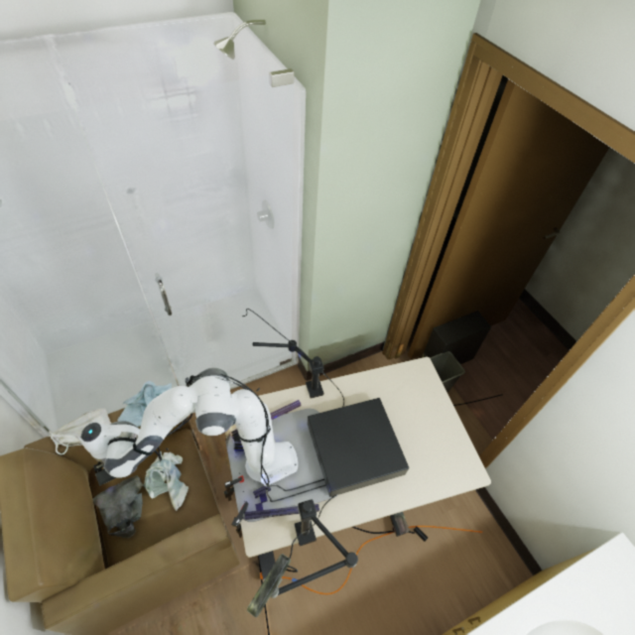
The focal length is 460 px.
1. So how far away from us is the dark gray cloth at pixel (117, 500) in this picture? (Unit: meters)
2.07 metres
2. Estimate the distance between the camera and the small beige drawstring bag at pixel (61, 435). (Unit: meters)
2.08 metres
3. I need the actual distance from the point at (357, 494) to the small beige drawstring bag at pixel (61, 435), not the on-screen one. (Unit: meters)
1.35 metres
